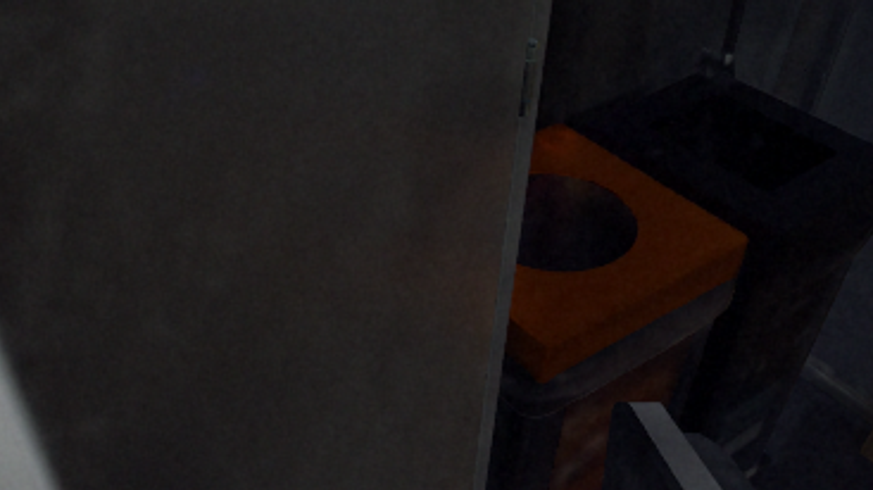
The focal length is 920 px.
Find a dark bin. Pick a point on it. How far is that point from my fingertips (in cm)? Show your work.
Where the fingertips would meet: pixel (332, 414), depth ≈ 15.2 cm
Dark bin: pixel (843, 200), depth ≈ 114.2 cm
Ahead = object depth - fingertip depth = 114.2 - 15.2 = 99.0 cm
Right of the fingertips ≈ 62.1 cm
Down from the fingertips ≈ -18.9 cm
Straight-line distance = sqrt(ahead^2 + right^2 + down^2) = sqrt(99.0^2 + 62.1^2 + (-18.9)^2) = 118.4 cm
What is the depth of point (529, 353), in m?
0.992
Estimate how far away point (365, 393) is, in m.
0.271
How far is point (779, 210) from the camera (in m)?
1.126
